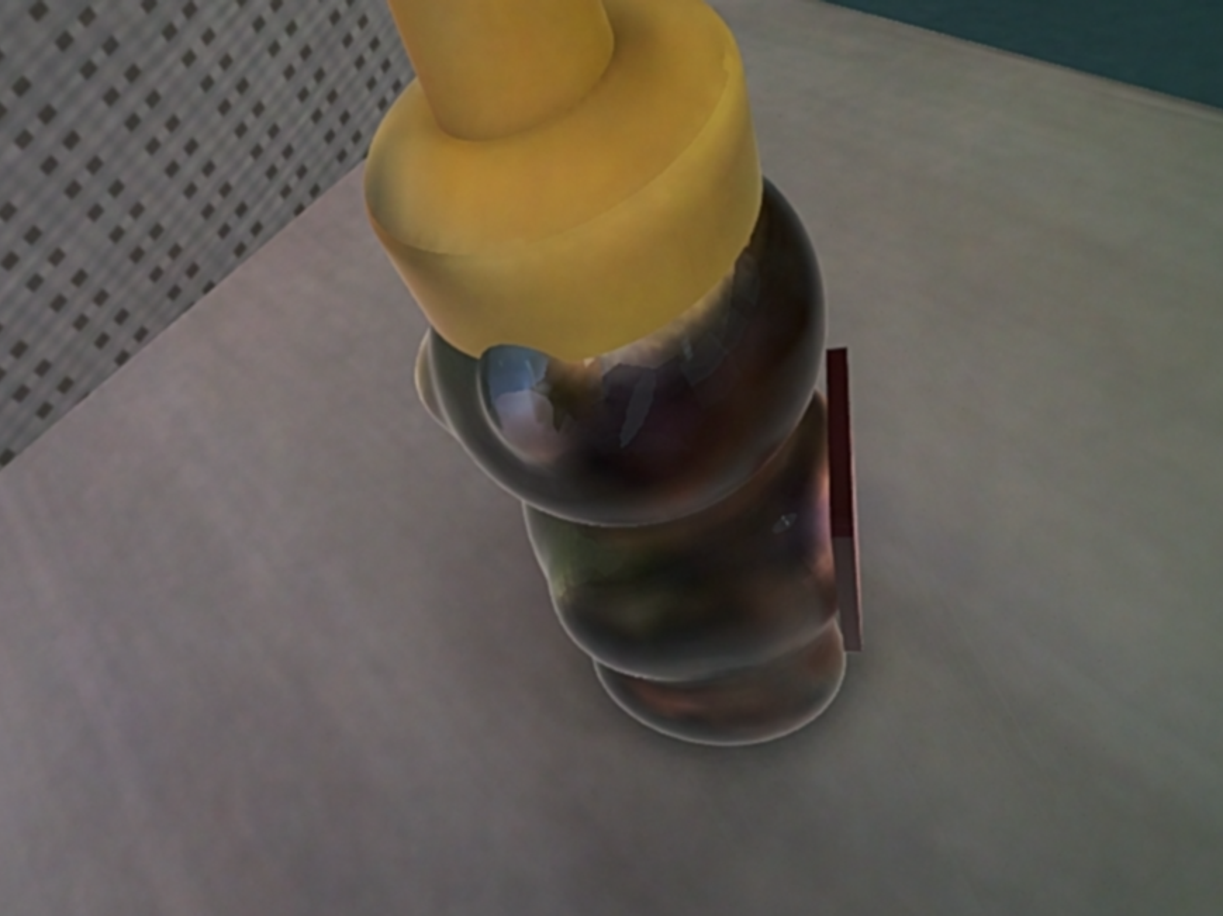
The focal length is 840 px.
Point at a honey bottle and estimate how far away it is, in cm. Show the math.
Pixel: (724, 639)
Edge pixels: (537, 559), (851, 420)
Apparent size = sqrt((851 - 537)^2 + (559 - 420)^2) = 343 px
True size ≈ 5.1 cm
Depth = focal length * true size / apparent size = 840 * 5.1 / 343 = 12.5 cm
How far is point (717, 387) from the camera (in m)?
0.09
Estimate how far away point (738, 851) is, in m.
0.17
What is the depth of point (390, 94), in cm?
71.9
